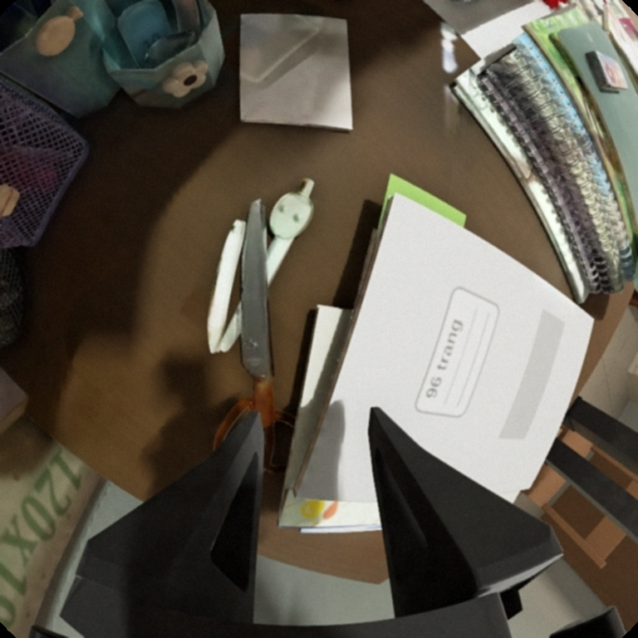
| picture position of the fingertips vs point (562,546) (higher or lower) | higher |
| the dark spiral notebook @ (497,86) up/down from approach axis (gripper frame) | up: 155 millimetres |
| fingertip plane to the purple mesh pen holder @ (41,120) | 29 millimetres |
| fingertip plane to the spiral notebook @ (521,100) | 94 millimetres |
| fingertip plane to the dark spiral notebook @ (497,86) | 97 millimetres |
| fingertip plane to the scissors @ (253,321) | 58 millimetres |
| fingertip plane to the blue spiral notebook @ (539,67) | 79 millimetres |
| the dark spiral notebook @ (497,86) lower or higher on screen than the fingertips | higher |
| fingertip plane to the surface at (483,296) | 53 millimetres |
